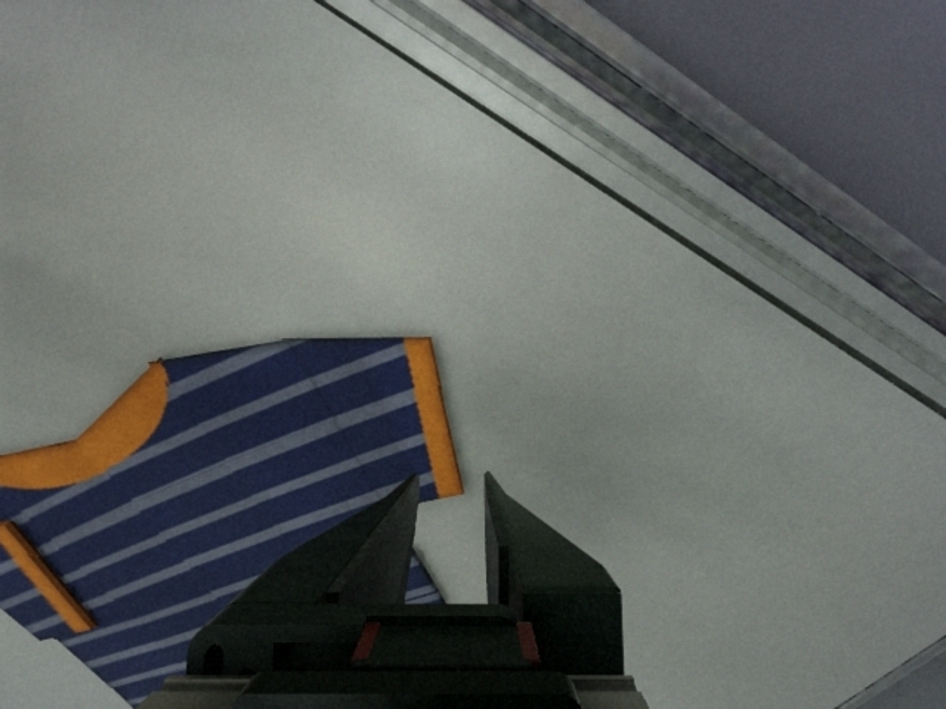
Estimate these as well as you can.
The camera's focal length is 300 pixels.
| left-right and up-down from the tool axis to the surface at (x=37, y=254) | left by 0.216 m / up by 0.122 m |
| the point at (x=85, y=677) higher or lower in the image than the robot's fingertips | lower |
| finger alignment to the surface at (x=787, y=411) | right by 0.186 m / up by 0.039 m |
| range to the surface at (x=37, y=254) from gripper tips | 0.249 m |
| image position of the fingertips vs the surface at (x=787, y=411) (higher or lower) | lower |
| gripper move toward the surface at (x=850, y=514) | right by 0.244 m / down by 0.027 m / forward by 0.049 m |
